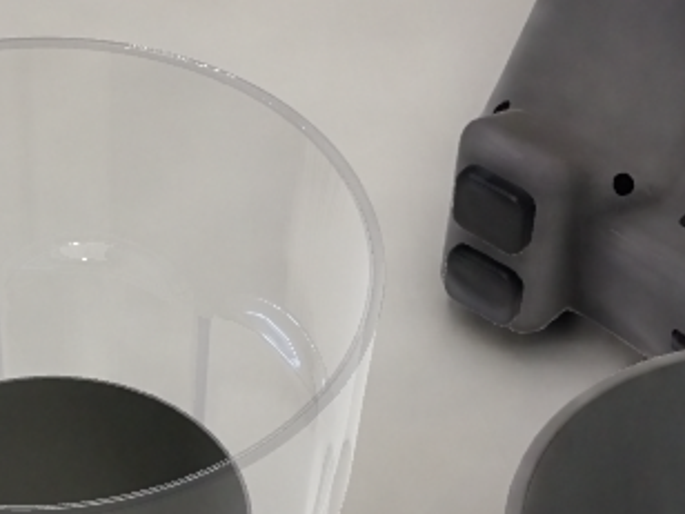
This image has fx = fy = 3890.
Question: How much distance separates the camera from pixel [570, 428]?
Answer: ~56.6 cm

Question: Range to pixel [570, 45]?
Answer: ~72.9 cm

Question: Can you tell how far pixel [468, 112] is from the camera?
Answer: ~77.2 cm

